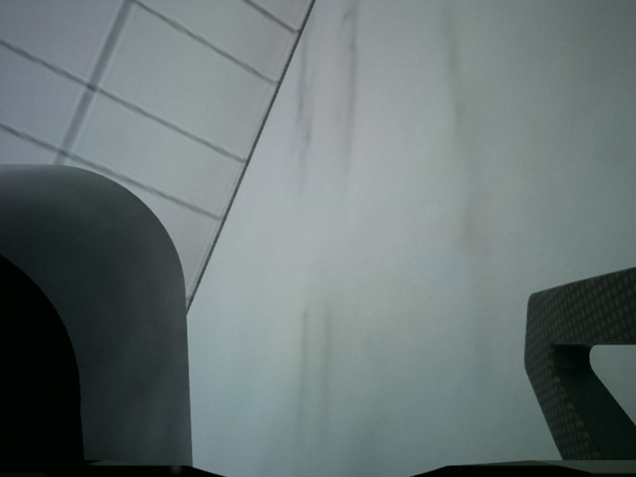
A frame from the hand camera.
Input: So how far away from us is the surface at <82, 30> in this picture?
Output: roughly 0.475 m
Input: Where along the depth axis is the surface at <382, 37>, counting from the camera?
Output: roughly 0.419 m
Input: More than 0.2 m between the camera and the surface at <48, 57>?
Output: yes
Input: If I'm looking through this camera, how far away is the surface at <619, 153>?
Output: roughly 0.245 m
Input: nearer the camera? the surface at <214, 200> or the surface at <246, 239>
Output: the surface at <246, 239>
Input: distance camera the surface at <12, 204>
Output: roughly 0.019 m
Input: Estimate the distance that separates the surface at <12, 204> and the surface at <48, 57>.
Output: roughly 0.506 m
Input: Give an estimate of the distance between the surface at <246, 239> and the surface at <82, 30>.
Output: roughly 0.206 m
